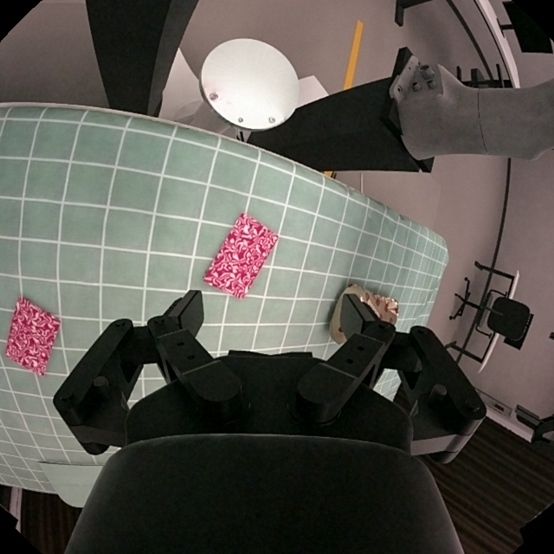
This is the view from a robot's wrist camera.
Guess how far the surface at x=471, y=144 is from the lens.
25.9 cm
Report the depth value at the surface at x=187, y=212.
23.2 cm
How far do you reckon the surface at x=299, y=313 is from the surface at x=400, y=488?
32.9 cm
Along the viewing direction, how far away is the surface at x=400, y=488?
2.1 cm
